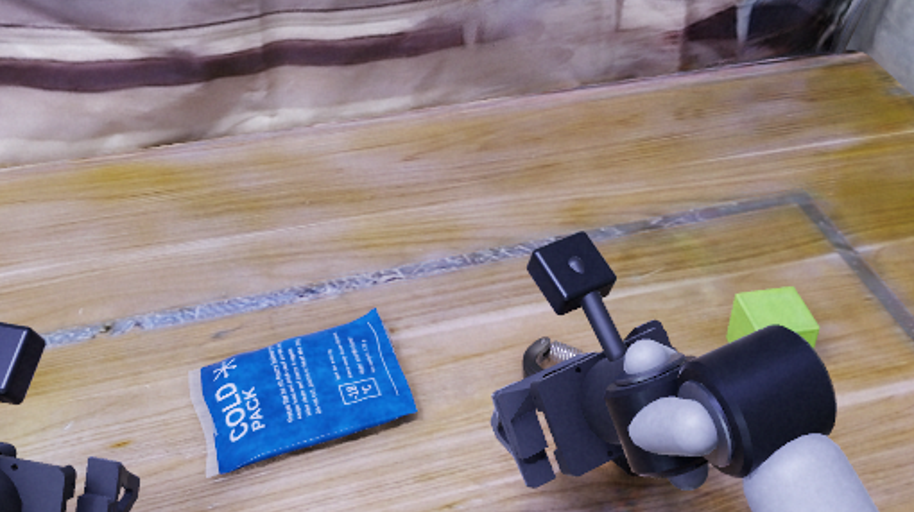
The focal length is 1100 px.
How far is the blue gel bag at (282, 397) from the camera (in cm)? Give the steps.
Actual span ≈ 16.3 cm
Edges: (201, 425), (397, 359)
Apparent span = √((397 − 201)² + (425 − 359)²) = 207 px
Depth = focal length × actual span ÷ apparent span = 1100 × 16.3 ÷ 207 = 86.6 cm
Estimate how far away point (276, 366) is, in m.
0.890
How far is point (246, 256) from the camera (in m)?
1.020
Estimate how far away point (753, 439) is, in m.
0.523
